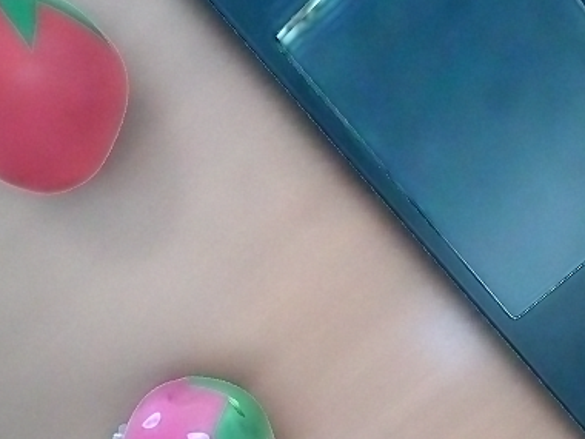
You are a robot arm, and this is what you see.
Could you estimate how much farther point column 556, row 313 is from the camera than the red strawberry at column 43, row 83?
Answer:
Point column 556, row 313 is more remote from the camera than the red strawberry at column 43, row 83 by 24 mm.
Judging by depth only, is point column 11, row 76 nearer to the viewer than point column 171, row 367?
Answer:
yes
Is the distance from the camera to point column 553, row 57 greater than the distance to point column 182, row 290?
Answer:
no
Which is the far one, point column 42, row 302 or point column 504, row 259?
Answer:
Between point column 504, row 259 and point column 42, row 302, the one that lies farther from the camera is point column 42, row 302.
